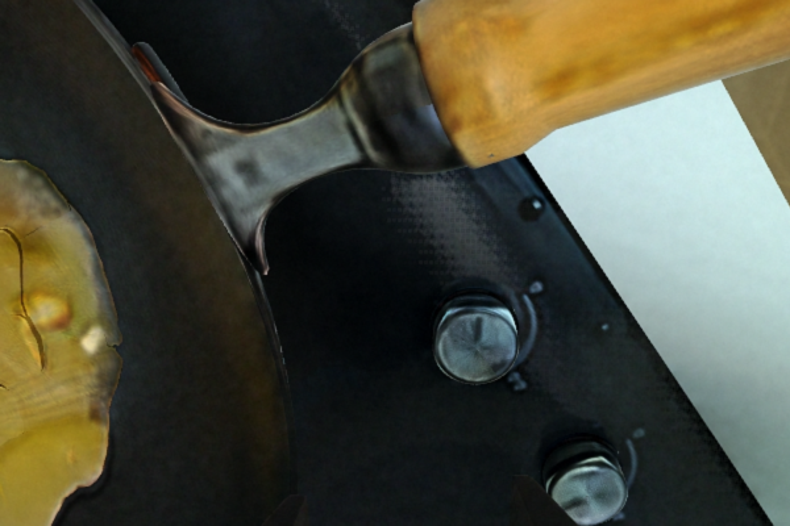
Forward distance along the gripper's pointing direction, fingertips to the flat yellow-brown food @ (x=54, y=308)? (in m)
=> roughly 0.137 m
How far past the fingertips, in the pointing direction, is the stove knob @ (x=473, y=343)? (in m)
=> roughly 0.174 m
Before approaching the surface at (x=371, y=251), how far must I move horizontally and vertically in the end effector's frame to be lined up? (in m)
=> 0.018 m left, 0.033 m down
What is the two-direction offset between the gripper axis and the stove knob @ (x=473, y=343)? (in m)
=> 0.029 m right, 0.068 m down
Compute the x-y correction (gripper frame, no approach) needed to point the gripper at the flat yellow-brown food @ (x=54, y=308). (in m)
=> 0.136 m left, 0.030 m down
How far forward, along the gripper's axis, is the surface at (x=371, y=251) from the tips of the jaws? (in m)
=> roughly 0.201 m
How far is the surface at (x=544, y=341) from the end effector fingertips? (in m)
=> roughly 0.219 m
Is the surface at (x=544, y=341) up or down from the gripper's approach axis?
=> down
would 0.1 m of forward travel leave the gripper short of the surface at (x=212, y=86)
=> yes
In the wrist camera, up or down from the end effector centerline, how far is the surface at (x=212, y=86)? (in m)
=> 0.043 m up
